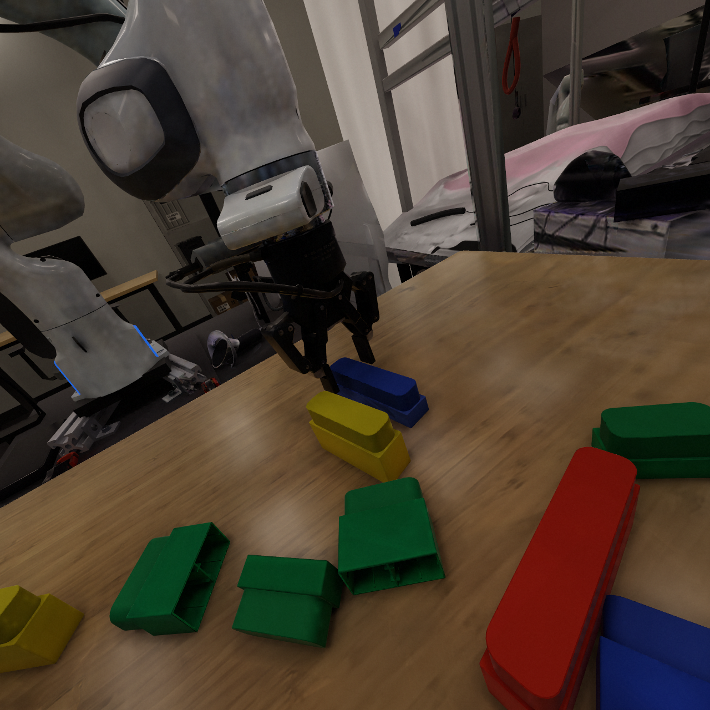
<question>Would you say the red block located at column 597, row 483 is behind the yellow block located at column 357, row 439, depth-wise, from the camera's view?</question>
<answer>No.</answer>
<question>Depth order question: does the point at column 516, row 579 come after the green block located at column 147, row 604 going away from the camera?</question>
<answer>No.</answer>
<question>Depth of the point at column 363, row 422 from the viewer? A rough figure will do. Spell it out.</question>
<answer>Twenty-seven centimetres.</answer>
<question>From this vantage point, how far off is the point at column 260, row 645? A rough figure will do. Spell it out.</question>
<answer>Twenty-one centimetres.</answer>
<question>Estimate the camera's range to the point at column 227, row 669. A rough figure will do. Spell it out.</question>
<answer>Twenty centimetres.</answer>
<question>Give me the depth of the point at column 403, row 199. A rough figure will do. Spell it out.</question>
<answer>One hundred thirty-two centimetres.</answer>
